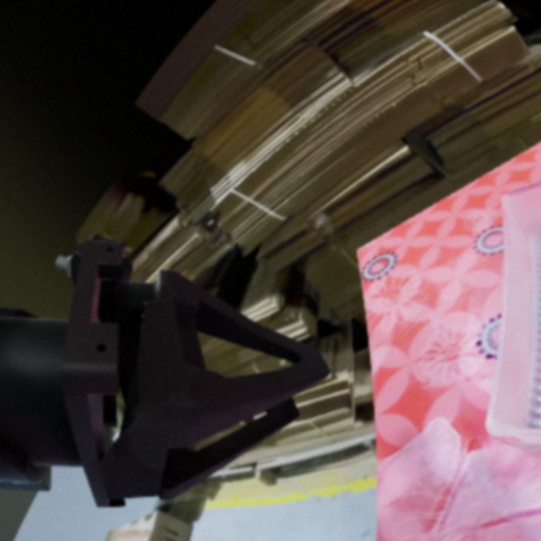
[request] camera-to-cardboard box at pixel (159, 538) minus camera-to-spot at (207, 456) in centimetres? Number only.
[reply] 93.0
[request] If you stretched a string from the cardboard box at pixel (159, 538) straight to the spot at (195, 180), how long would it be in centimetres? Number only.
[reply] 147.4
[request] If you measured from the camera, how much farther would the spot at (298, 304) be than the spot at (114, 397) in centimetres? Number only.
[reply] 73.3
